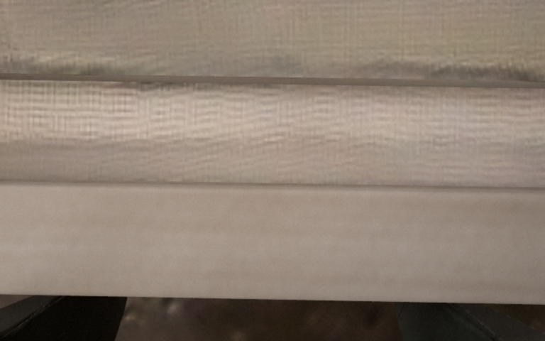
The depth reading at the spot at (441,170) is 11.2 centimeters.
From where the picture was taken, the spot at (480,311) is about 9.8 centimeters away.
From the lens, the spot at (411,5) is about 10.4 centimeters away.
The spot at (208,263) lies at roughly 9.6 centimeters from the camera.
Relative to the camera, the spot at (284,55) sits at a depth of 10.4 centimeters.
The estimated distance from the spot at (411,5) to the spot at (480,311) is 7.0 centimeters.
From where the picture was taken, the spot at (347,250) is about 9.6 centimeters away.
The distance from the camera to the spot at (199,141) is 11.3 centimeters.
